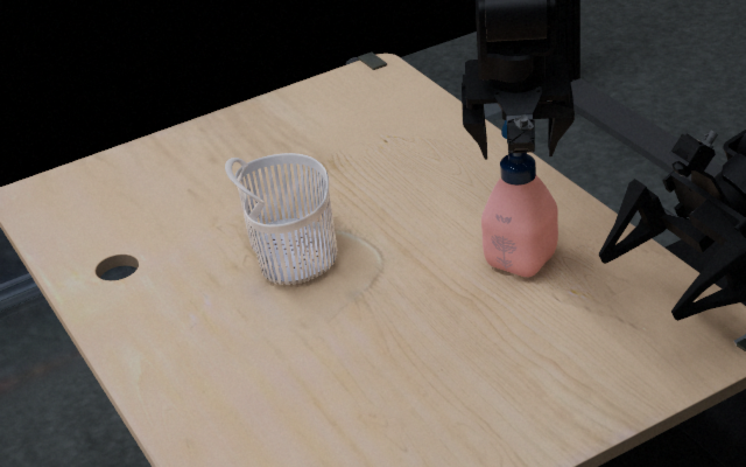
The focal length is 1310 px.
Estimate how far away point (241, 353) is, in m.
1.368
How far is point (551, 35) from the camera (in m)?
1.244
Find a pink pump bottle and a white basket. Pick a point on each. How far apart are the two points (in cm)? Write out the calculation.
Pink pump bottle: at (506, 221), depth ≈ 138.7 cm
White basket: at (323, 246), depth ≈ 144.0 cm
Offset in the image plane ≈ 19.7 cm
Depth offset = 144.0 − 138.7 = 5.3 cm
Distance = √(offset in the image plane² + depth offset²) = √(19.7² + 5.3²) = 20.4 cm
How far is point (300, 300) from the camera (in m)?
1.430
